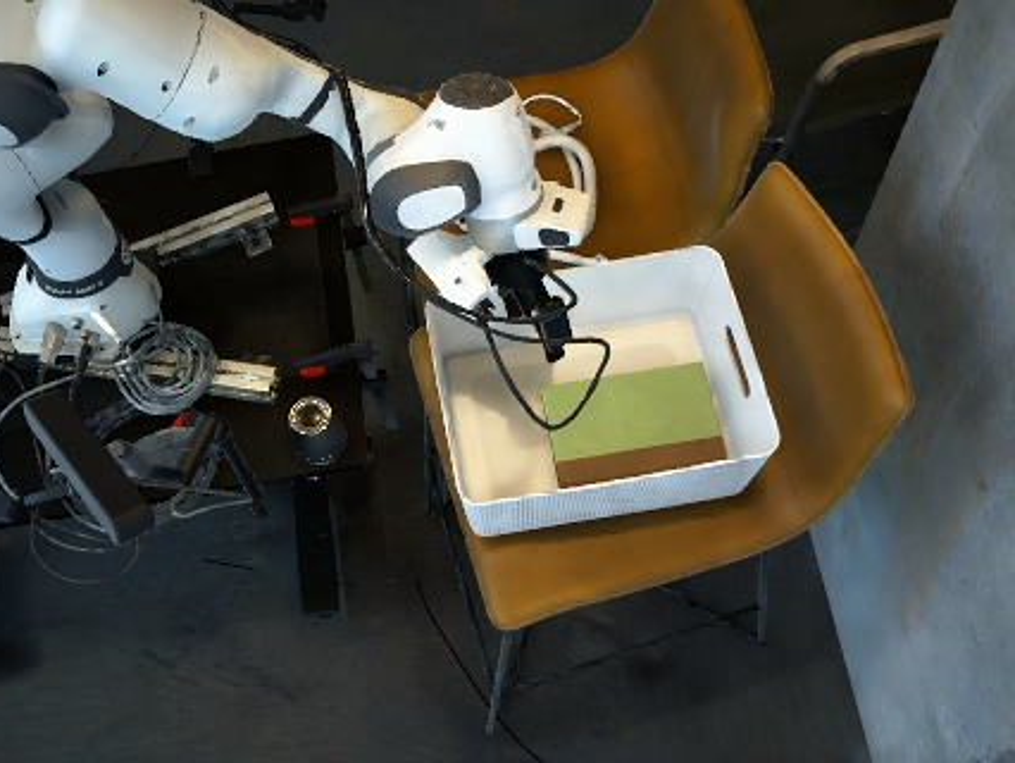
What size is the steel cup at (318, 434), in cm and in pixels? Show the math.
True size: about 9.1 cm
Edges: (309, 398), (325, 462)
Apparent size = sqrt((325 - 309)^2 + (462 - 398)^2) = 66 px
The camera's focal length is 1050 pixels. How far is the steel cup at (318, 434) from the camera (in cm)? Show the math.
Depth = focal length * true size / apparent size = 1050 * 9.1 / 66 = 144.8 cm
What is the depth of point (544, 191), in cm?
109.6
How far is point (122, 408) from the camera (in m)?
1.50
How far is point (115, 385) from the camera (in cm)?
151.8
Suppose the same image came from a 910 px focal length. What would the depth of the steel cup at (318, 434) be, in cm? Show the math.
Depth = focal length * true size / apparent size = 910 * 9.1 / 66 = 125.5 cm
